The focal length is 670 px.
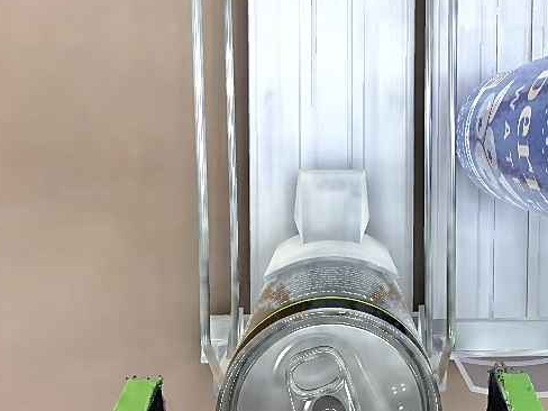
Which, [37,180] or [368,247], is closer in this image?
[368,247]

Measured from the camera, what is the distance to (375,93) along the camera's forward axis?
0.26 metres

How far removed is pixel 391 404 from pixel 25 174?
19.0cm

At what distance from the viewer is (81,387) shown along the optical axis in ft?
0.96

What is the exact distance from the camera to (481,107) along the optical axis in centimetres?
21.4

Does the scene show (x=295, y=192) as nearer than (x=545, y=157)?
No

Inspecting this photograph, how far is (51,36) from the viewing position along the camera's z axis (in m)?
0.28

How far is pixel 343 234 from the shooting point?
23.9 centimetres

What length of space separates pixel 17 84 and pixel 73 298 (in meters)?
0.09

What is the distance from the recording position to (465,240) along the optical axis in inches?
10.38

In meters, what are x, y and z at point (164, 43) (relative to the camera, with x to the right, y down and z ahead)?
(-0.043, -0.065, 0.276)

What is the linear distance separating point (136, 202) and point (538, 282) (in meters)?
0.17

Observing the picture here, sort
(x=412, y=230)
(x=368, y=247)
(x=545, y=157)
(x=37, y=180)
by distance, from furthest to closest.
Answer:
1. (x=37, y=180)
2. (x=412, y=230)
3. (x=368, y=247)
4. (x=545, y=157)

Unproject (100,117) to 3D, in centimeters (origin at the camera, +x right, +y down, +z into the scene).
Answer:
(-6.8, -3.6, 28.1)

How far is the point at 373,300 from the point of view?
166 millimetres

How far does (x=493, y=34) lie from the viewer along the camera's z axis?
0.25 meters

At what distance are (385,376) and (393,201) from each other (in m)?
0.12

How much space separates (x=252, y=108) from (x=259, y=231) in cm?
4.9

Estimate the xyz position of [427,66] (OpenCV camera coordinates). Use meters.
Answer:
(0.056, -0.050, 0.237)

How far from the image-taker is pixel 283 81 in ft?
0.86

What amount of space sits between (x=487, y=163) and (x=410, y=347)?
7.9 cm

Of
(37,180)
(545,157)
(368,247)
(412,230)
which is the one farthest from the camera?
(37,180)
